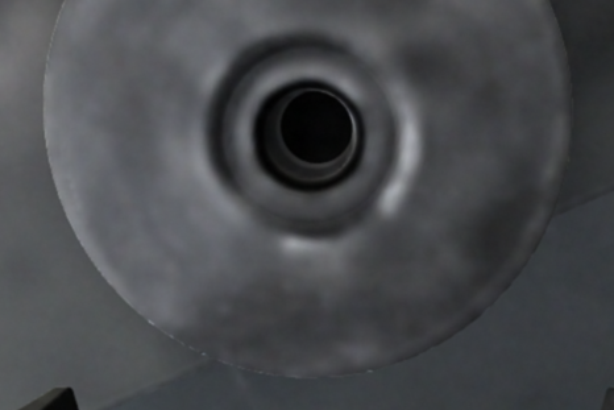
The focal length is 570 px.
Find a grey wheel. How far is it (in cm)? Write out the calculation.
Location: (150, 185)
Edge pixels: (43, 112), (572, 112)
Span in the image = 572 - 43 = 529 px
Actual span: about 9.7 cm
Depth = focal length * actual span / span in the image = 570 * 9.7 / 529 = 10.5 cm
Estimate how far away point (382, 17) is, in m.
0.10
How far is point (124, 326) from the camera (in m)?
0.16
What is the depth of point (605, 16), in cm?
13.9
